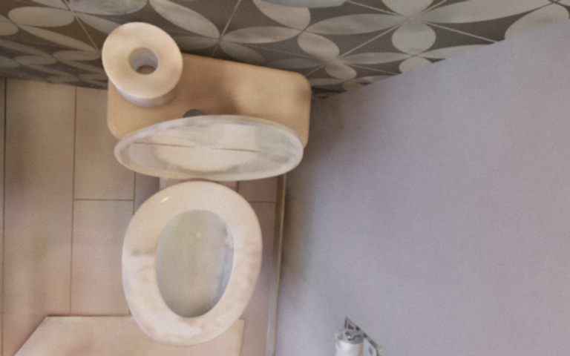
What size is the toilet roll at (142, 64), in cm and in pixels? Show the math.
Actual size ≈ 10.7 cm
Opposite edges: (115, 85), (174, 40)
Apparent size = √((174 - 115)² + (85 - 40)²) = 74 px
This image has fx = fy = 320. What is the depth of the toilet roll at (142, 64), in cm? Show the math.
Distance from the camera = focal length × actual size / apparent size = 320 × 10.7 / 74 = 46.3 cm
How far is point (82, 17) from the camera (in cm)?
50.8
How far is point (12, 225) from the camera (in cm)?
108.0
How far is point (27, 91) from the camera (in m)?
1.065
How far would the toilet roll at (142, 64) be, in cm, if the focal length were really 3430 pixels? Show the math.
Distance from the camera = focal length × actual size / apparent size = 3430 × 10.7 / 74 = 496.0 cm
